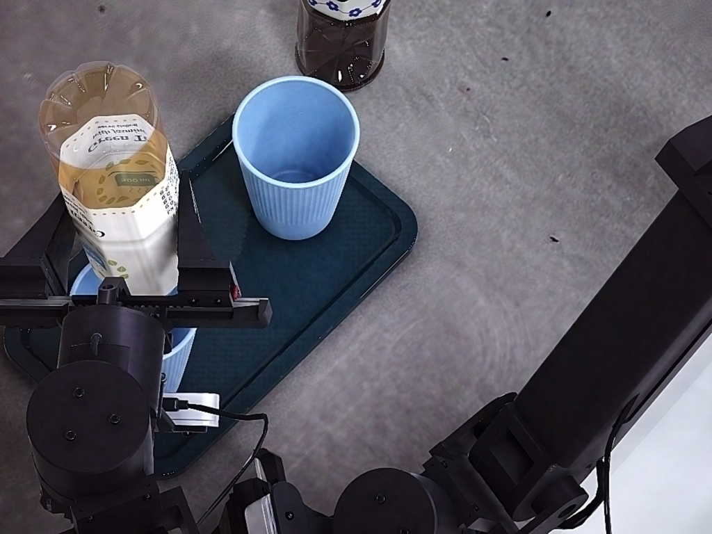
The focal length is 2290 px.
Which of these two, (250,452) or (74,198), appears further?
(250,452)

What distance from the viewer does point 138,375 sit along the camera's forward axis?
1229mm

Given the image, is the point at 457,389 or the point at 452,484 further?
the point at 457,389

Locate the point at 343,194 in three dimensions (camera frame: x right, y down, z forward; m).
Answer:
(-0.008, -0.050, 1.582)

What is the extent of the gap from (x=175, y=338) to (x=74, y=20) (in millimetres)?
277

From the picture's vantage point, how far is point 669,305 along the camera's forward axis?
3.927 ft

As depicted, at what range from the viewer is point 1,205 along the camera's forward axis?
1.572 meters

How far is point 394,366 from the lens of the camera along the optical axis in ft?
5.032

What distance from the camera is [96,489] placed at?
1.159 meters

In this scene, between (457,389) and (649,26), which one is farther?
(649,26)

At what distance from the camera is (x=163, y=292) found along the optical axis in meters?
1.332

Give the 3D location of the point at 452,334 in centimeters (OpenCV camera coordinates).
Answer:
(6.6, 4.5, 154.7)

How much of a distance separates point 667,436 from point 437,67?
1.048ft

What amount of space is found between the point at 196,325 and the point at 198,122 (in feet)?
1.222

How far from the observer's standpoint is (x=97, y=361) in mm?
1164

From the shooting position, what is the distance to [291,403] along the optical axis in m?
1.518

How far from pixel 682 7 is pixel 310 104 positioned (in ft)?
1.053
